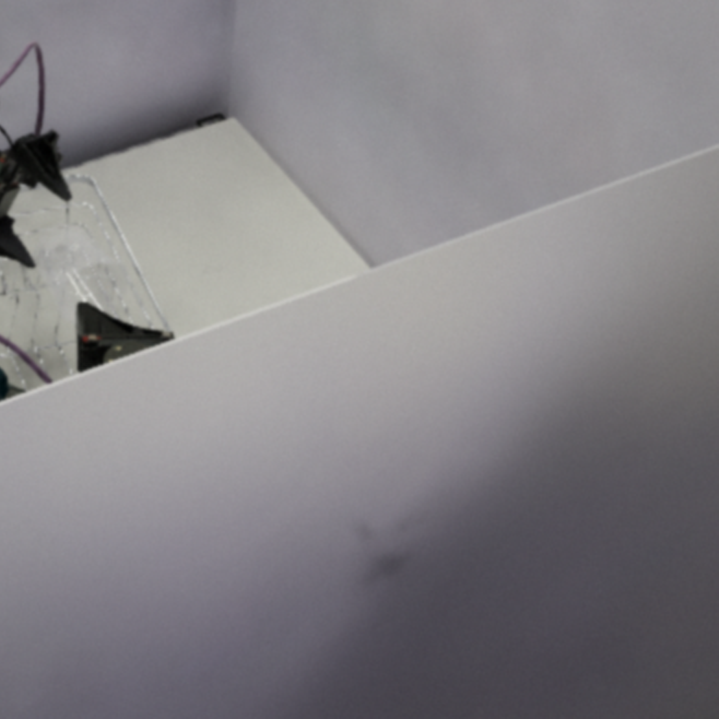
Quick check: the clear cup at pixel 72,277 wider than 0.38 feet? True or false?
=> false
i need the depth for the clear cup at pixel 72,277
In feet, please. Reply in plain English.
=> The camera's distance to the clear cup at pixel 72,277 comes out to 12.8 feet.
